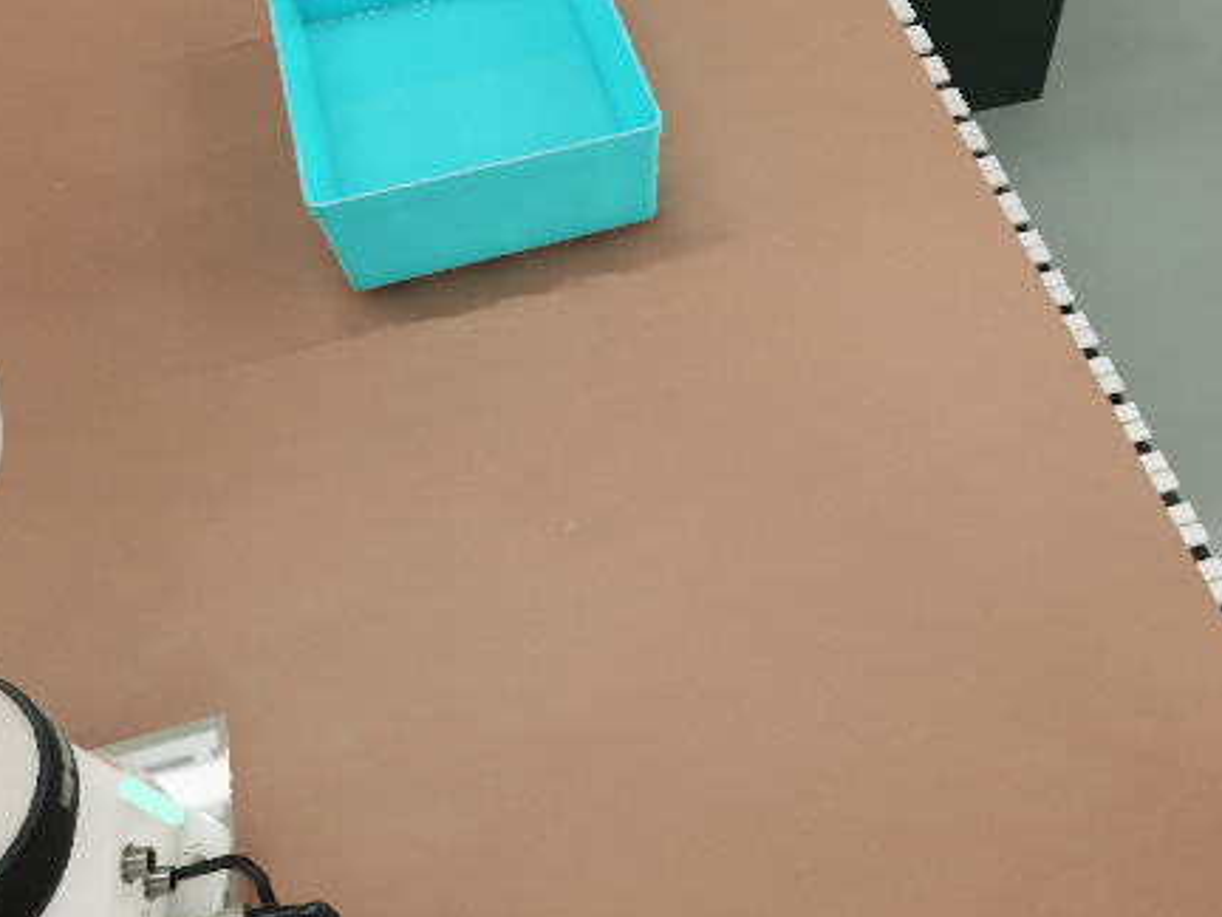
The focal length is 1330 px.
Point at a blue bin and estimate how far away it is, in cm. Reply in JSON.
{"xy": [454, 86], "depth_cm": 107.1}
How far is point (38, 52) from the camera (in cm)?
110.0
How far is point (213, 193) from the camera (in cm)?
100.4
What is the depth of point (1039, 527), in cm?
83.3
